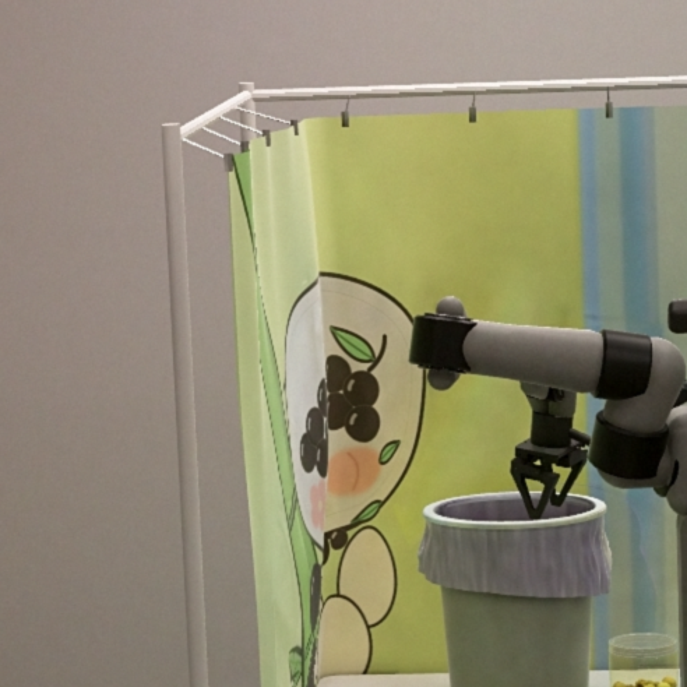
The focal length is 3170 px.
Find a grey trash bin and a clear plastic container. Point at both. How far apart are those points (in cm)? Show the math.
Grey trash bin: pixel (527, 680), depth ~ 454.2 cm
Clear plastic container: pixel (627, 648), depth ~ 449.2 cm
Difference in the image plane ~ 14.9 cm
Depth difference = 454.2 - 449.2 = 5.0 cm
Distance = sqrt(difference in the image plane**2 + depth difference**2) = sqrt(14.9**2 + 5.0**2) = 15.7 cm
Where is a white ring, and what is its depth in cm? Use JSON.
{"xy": [430, 511], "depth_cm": 459.0}
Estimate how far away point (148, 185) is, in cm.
607.1
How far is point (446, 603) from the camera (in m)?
4.592
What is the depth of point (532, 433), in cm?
434.3
